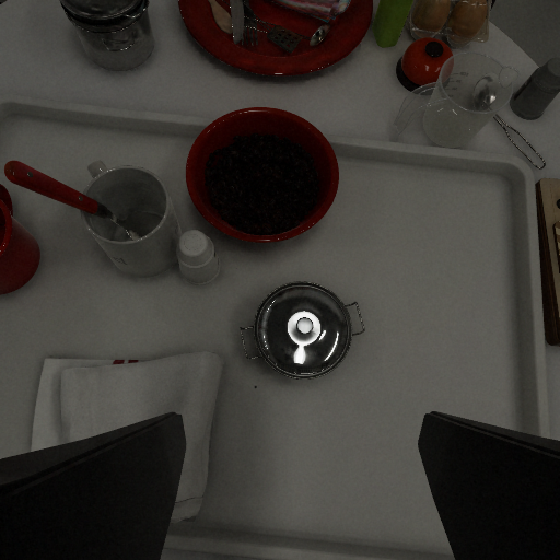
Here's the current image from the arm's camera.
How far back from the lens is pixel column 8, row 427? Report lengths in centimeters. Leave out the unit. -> 45.4
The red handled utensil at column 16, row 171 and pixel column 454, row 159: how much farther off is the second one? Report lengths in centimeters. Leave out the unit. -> 19.7
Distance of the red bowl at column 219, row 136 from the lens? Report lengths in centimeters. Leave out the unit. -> 51.7
